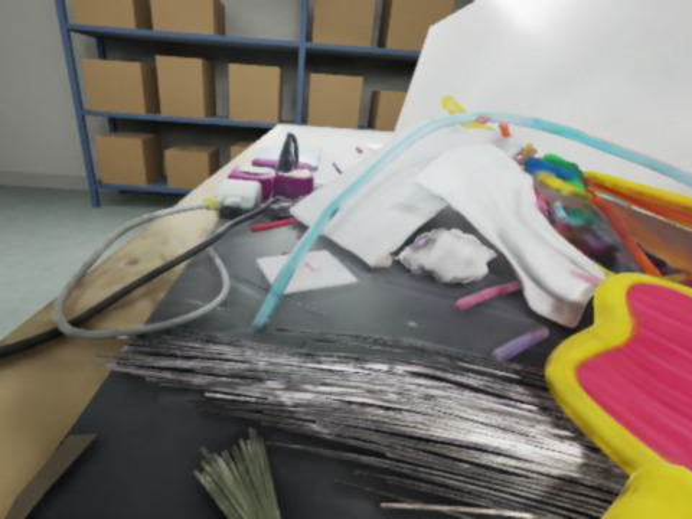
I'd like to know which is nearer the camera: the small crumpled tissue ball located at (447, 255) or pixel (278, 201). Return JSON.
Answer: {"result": "small crumpled tissue ball located at (447, 255)"}
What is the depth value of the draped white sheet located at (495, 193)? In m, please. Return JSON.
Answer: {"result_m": 0.288}
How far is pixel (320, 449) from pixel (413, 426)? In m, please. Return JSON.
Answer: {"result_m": 0.037}
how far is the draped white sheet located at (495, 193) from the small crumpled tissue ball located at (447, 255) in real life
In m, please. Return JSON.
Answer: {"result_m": 0.066}
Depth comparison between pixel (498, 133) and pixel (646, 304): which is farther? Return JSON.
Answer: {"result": "pixel (498, 133)"}
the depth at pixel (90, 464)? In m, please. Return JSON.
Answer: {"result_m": 0.113}
